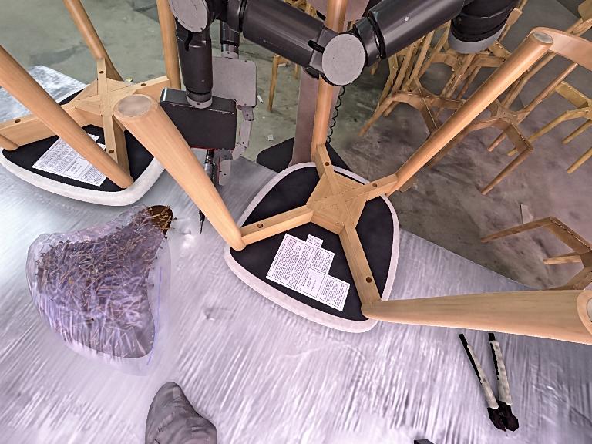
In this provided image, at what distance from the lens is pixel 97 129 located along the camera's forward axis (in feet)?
2.354

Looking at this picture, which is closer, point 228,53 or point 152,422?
point 152,422

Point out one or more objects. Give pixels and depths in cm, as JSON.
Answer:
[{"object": "light wood chair", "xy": [296, 245], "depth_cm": 61.8}, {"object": "long pale handled cutters", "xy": [500, 411], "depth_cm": 53.0}]

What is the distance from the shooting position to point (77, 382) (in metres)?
0.501

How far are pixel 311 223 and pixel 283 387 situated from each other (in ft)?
1.271

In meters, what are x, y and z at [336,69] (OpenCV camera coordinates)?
(0.068, -0.254, 0.397)

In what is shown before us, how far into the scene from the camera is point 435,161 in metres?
1.746

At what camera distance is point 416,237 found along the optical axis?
716mm

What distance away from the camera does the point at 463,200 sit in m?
1.718

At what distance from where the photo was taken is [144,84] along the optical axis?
28.78 inches

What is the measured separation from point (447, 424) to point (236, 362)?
1.600 feet

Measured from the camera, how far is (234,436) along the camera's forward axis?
48.6 cm

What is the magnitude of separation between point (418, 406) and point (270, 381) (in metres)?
0.338

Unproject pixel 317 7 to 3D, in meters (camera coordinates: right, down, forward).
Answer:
(0.057, -0.576, 0.639)

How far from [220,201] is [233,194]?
0.333 meters

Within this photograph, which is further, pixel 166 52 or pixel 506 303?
pixel 166 52

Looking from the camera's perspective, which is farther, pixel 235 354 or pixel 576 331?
pixel 235 354

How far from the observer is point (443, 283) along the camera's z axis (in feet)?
2.177
